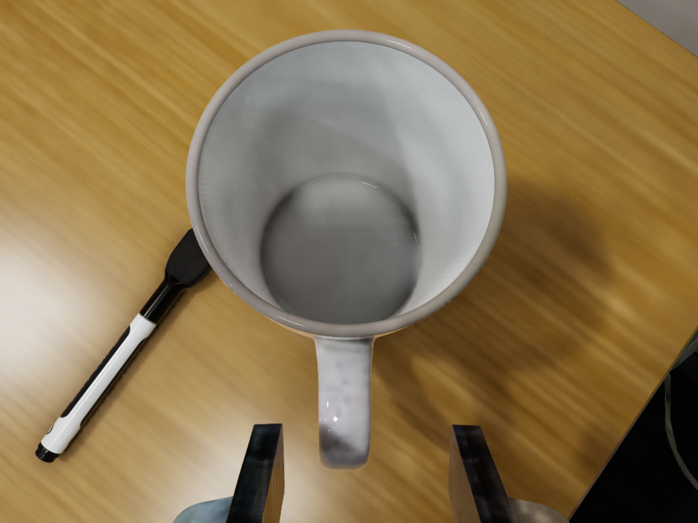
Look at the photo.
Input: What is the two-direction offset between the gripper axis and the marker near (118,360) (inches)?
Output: left by 4.2in; down by 1.1in
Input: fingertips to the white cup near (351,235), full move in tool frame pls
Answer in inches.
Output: left by 0.1in; up by 0.9in; forward by 5.3in
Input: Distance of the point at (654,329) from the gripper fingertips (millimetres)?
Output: 188mm
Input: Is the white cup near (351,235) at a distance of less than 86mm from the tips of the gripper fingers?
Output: nope
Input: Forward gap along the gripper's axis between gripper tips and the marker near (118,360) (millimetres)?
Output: 102mm
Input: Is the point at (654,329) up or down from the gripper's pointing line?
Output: down
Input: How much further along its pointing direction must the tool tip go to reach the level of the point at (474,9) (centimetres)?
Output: 19.8cm
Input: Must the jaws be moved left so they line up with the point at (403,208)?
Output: nope
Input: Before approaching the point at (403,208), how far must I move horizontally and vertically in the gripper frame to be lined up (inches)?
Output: right by 0.9in; up by 1.4in
